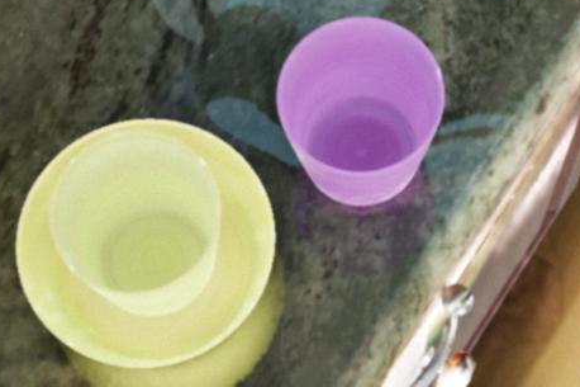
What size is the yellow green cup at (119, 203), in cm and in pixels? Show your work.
True size ≈ 8.0 cm
Endpoints: (65, 167), (214, 266)
Size in the image = √((214 - 65)² + (266 - 167)²) = 179 px
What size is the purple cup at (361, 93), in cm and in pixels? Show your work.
True size ≈ 8.6 cm
Endpoints: (316, 185), (396, 24)
Size in the image = √((396 - 316)² + (185 - 24)²) = 180 px
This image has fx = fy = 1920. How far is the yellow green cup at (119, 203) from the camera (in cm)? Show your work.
Depth = focal length · true size / size in the image = 1920 · 8.0 / 179 = 85.8 cm
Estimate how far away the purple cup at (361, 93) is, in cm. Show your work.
Depth = focal length · true size / size in the image = 1920 · 8.6 / 180 = 91.7 cm
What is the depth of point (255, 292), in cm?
89.3
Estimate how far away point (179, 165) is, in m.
0.888
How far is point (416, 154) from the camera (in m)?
0.863
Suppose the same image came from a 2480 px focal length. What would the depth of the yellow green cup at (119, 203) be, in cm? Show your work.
Depth = focal length · true size / size in the image = 2480 · 8.0 / 179 = 110.8 cm
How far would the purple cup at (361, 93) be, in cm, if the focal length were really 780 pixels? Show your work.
Depth = focal length · true size / size in the image = 780 · 8.6 / 180 = 37.3 cm
